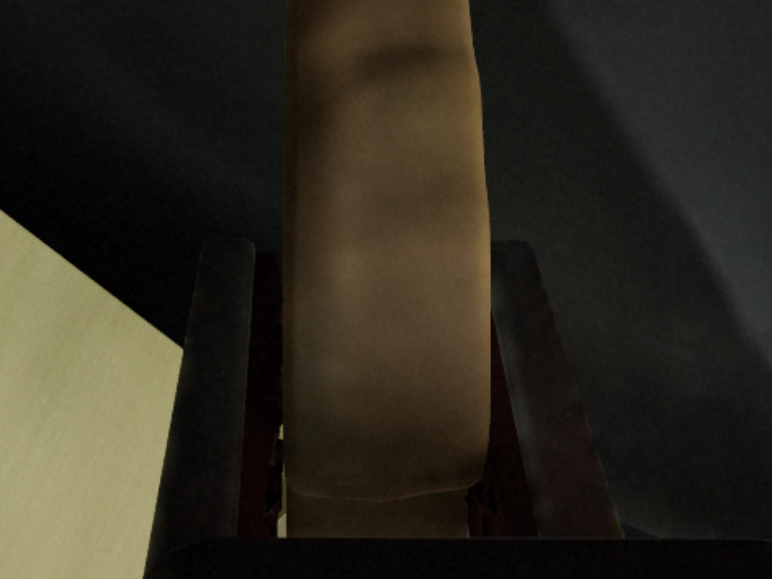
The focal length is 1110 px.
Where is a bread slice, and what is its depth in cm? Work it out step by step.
Pixel: (372, 41)
Endpoints: (282, 174), (485, 174)
Apparent size = 485 - 282 = 203 px
True size ~ 1.7 cm
Distance from the camera = focal length * true size / apparent size = 1110 * 1.7 / 203 = 9.3 cm
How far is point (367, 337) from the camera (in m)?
0.090
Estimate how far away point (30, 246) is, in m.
0.410
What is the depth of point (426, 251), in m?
0.090
